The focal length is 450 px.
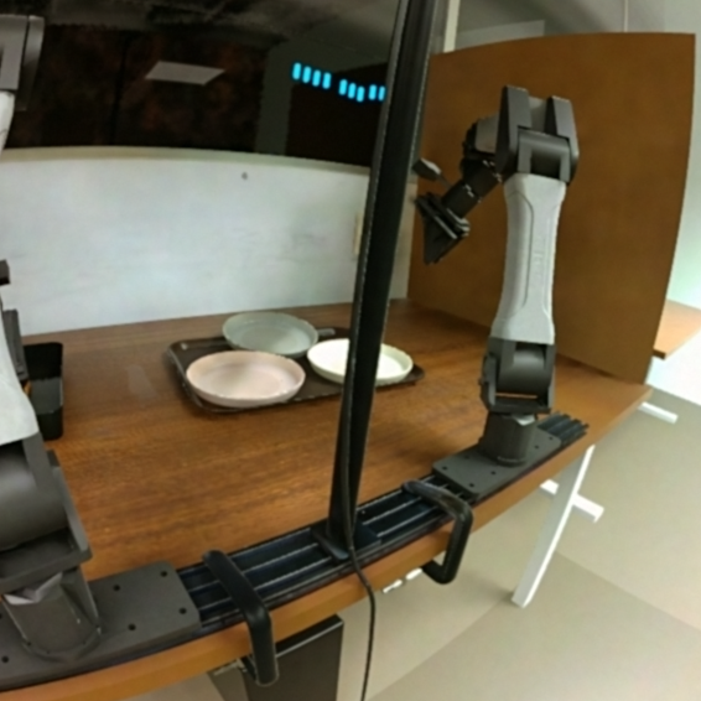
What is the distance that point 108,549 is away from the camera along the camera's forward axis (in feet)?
1.125

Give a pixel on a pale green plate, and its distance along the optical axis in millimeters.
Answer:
(273, 337), 882 millimeters

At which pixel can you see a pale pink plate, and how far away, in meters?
[280,382], 0.715 meters

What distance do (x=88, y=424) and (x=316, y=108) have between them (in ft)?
3.056

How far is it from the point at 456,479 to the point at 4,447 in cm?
41.7

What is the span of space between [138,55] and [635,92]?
1081 millimetres

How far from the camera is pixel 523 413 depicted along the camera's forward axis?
1.590ft

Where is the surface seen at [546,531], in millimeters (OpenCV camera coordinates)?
(499, 477, 1024)

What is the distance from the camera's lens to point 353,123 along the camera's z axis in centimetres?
113.4

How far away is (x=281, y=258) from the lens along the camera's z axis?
1115 mm

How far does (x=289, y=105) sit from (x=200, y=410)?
803 mm

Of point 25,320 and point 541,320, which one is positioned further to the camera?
point 25,320

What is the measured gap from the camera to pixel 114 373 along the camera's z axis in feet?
2.246

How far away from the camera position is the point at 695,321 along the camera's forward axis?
174.6 cm

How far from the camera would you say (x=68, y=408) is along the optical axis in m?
0.559

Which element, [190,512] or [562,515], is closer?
[190,512]

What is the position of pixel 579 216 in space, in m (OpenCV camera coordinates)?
(0.518, -0.307, 0.902)

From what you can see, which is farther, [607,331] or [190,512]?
[607,331]

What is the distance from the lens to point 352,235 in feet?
4.005
